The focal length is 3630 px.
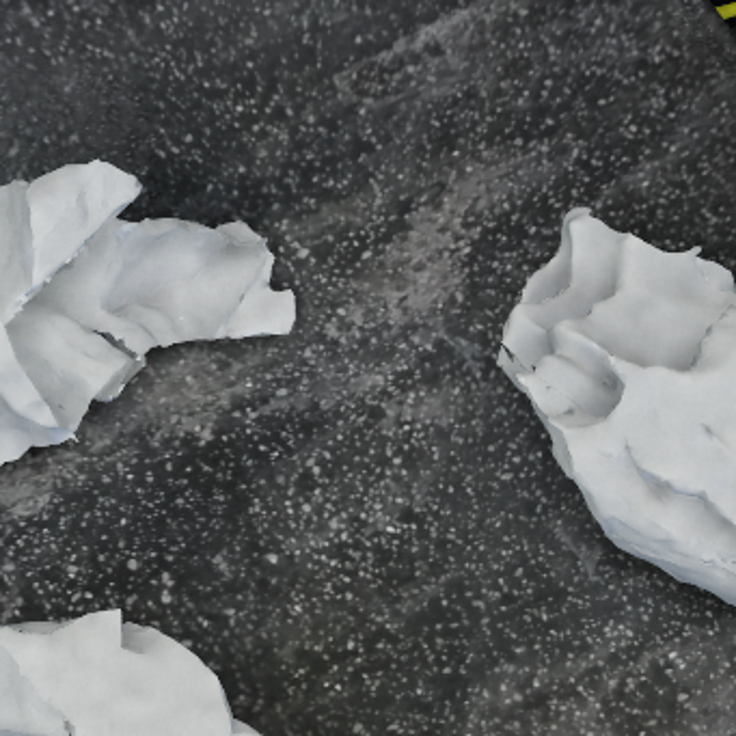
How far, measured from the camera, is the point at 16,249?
126.1 cm

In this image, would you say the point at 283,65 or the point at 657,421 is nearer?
the point at 657,421

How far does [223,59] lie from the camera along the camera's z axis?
4.500 feet

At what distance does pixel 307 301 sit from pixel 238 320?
29mm

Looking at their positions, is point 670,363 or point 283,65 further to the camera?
point 283,65

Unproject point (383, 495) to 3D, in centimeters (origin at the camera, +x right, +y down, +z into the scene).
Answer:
(0.5, 4.5, 129.5)

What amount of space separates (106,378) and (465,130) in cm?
18.1

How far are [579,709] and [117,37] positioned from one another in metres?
0.315

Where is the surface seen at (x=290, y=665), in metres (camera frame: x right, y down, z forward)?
(-0.027, 0.104, 1.263)

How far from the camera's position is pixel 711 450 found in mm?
1229

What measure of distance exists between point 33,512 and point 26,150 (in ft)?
0.484

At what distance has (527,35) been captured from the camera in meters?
1.384

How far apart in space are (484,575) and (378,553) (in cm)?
3.8

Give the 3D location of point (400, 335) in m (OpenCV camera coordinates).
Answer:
(0.012, -0.012, 1.324)

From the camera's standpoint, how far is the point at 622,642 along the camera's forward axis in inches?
50.19

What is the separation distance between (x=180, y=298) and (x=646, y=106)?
0.642ft

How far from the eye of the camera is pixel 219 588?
127.5 cm

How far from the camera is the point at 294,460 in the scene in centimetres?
129.9

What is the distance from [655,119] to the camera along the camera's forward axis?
1371 mm

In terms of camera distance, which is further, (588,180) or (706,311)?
(588,180)

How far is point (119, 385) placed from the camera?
4.227 ft
